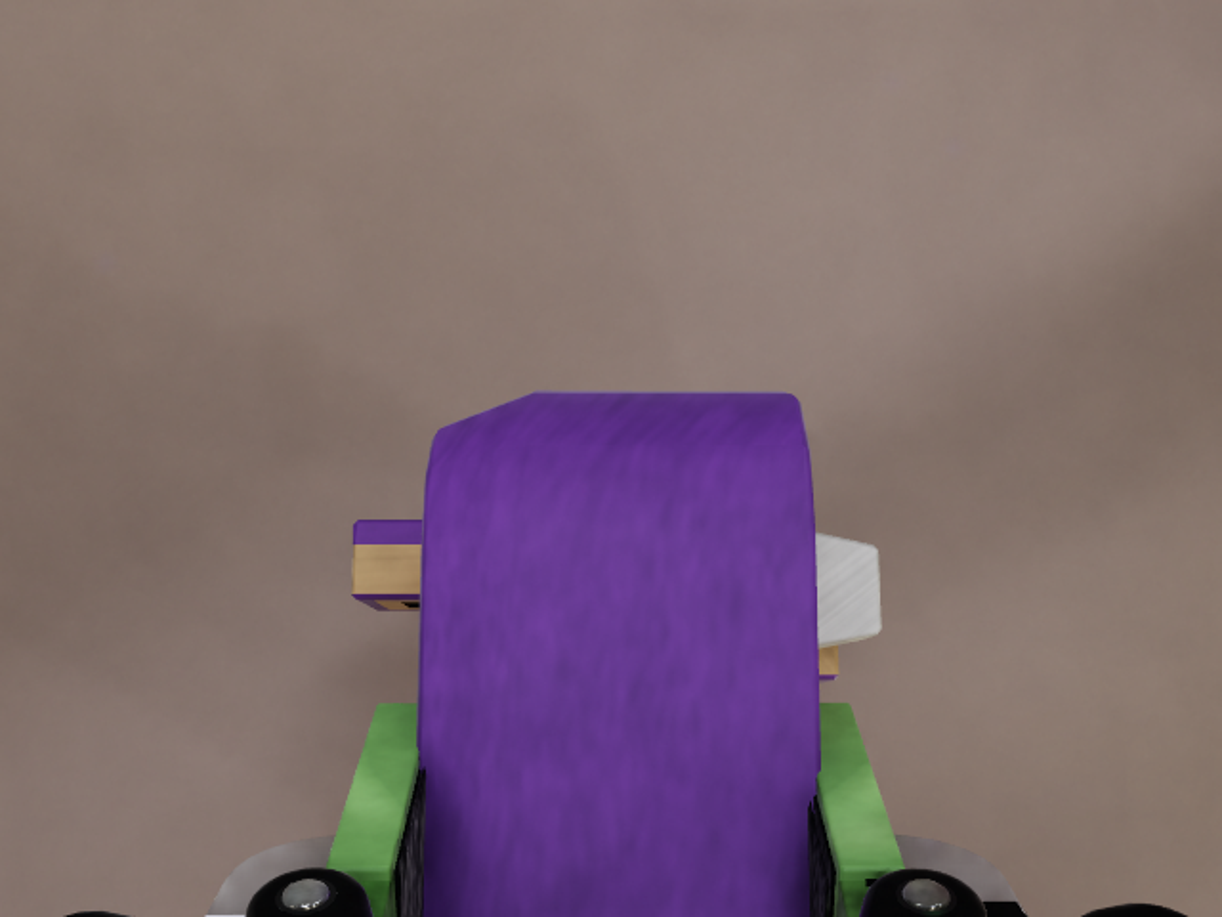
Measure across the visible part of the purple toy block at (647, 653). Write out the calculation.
Real size ≈ 4.7 cm
Endpoints: (418, 653), (819, 653)
Size in pixels = 819 − 418 = 401 px
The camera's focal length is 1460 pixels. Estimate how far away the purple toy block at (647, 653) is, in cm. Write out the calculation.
Depth = focal length × real size / size in pixels = 1460 × 4.7 / 401 = 17.1 cm
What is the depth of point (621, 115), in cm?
47.4
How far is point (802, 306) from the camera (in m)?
0.463
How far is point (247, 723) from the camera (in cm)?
43.9
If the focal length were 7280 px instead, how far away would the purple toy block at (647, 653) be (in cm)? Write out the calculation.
Depth = focal length × real size / size in pixels = 7280 × 4.7 / 401 = 85.3 cm
